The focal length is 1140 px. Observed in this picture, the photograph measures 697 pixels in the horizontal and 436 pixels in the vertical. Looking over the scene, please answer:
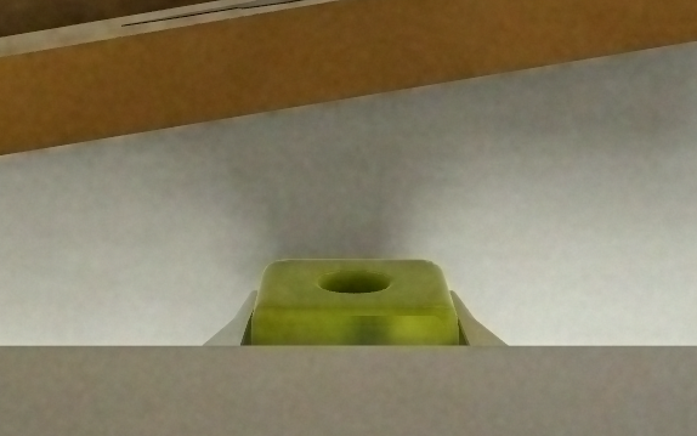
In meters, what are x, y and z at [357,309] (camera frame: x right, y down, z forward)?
(0.001, 0.014, 0.182)

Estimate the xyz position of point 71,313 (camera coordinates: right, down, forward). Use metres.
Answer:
(-0.065, 0.023, 0.271)

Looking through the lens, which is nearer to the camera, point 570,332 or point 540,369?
point 540,369

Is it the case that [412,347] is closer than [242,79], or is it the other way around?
[412,347]

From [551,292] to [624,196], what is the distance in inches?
1.10

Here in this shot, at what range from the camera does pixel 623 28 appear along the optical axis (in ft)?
0.631

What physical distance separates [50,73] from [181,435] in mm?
179

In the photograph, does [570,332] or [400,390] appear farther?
[570,332]

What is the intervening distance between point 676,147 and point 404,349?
23.7 centimetres

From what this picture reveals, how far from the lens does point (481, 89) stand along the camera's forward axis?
258mm

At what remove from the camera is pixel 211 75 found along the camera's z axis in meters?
0.195

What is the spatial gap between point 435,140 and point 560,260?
0.134 feet

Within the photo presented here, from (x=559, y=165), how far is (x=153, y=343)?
0.104m

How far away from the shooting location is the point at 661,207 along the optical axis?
0.264 metres

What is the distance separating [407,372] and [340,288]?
0.559ft

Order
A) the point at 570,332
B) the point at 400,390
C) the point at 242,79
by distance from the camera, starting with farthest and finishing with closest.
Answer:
the point at 570,332 > the point at 242,79 > the point at 400,390

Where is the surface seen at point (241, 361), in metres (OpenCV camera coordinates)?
(-0.003, 0.004, 0.034)

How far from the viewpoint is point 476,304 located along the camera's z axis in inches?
10.61

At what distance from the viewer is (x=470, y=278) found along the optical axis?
0.268 metres

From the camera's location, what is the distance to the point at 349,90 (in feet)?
0.640

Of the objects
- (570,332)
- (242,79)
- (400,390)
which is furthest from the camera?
(570,332)

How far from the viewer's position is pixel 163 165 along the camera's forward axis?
263 mm

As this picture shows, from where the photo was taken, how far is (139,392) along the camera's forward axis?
0.096 ft
